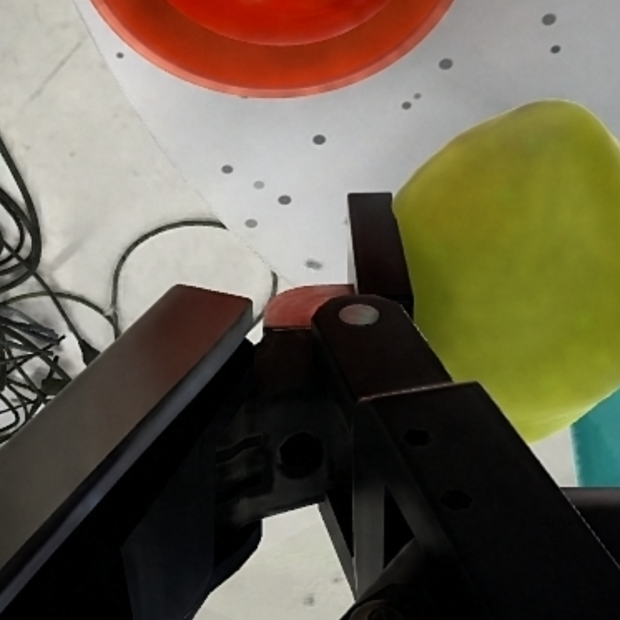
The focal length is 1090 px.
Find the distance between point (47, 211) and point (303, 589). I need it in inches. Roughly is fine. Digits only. 31
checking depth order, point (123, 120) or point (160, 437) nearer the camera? point (160, 437)
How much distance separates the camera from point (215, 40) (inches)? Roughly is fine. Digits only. 7
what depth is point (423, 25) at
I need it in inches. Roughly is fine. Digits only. 6
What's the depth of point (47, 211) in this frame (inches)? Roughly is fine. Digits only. 40
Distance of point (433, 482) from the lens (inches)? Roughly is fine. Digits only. 4
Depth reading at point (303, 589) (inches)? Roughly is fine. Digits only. 63
